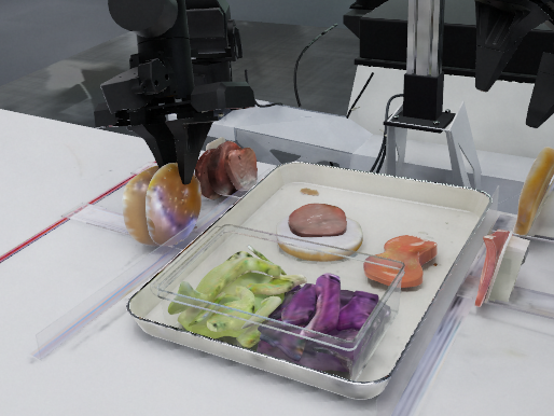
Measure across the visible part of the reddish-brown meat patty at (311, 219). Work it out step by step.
Actual size ~ 6.3 cm
Edge pixels: (288, 219), (346, 219)
Size in the image = 346 - 288 = 58 px
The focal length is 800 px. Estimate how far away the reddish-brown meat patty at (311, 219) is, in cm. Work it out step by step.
Depth = focal length * actual size / size in the image = 800 * 6.3 / 58 = 86.9 cm
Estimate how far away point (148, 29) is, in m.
0.783
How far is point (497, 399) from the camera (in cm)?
63.1
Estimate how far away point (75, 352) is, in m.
0.740
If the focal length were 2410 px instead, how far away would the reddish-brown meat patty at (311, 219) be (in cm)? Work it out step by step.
Depth = focal length * actual size / size in the image = 2410 * 6.3 / 58 = 261.8 cm
